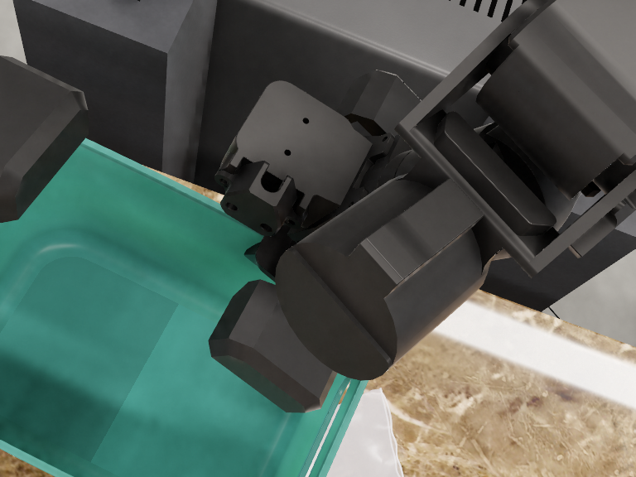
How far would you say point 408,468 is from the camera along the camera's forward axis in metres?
0.655

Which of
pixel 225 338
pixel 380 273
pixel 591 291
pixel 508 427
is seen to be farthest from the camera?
pixel 591 291

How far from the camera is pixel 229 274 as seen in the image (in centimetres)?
57.2

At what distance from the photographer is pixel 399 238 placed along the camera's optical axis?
298mm

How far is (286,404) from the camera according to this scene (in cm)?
42.4

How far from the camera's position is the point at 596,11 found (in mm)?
305

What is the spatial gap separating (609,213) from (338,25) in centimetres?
62.0

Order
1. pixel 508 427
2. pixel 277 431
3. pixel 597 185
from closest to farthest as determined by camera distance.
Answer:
pixel 597 185
pixel 277 431
pixel 508 427

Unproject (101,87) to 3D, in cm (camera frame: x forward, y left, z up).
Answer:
(83.5, 20.6, 14.4)

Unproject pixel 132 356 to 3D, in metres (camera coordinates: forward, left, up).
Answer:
(0.599, 0.126, -0.080)

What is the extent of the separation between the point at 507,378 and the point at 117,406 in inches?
11.95

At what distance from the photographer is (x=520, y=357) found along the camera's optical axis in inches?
27.68

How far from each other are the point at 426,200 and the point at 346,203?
8.8 cm

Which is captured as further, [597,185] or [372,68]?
[372,68]

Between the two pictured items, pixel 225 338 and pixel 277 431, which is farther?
pixel 277 431

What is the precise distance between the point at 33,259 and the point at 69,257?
0.024 m

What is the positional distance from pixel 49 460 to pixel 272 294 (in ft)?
0.801

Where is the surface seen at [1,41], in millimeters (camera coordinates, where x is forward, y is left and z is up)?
(1537, 554, 344)

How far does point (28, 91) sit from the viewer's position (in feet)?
1.123

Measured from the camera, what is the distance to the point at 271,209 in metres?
0.381

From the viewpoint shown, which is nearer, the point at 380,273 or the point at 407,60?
the point at 380,273

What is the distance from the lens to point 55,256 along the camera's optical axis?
0.613 metres

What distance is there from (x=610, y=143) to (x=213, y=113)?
2.808 ft
